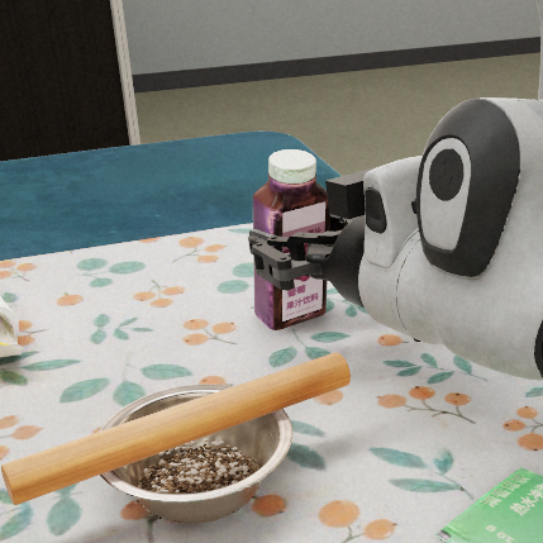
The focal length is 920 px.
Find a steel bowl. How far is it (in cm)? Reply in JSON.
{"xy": [276, 441], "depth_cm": 64.1}
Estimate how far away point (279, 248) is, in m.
0.774
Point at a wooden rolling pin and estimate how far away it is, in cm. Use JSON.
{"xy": [109, 453], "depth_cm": 58.6}
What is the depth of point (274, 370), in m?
0.790
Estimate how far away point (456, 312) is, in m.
0.600
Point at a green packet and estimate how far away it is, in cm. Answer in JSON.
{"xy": [522, 542], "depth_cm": 59.7}
